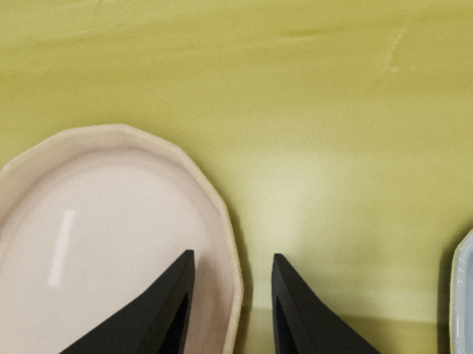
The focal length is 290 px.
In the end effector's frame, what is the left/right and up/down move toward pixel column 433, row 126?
Just 80mm to the right and 45mm up.
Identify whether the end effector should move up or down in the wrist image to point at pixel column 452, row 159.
It's up.
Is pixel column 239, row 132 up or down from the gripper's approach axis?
You'd move up.
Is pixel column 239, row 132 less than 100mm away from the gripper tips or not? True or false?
True
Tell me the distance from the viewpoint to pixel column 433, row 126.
116mm from the camera.
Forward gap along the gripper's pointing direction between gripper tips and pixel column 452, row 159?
It's 22mm.
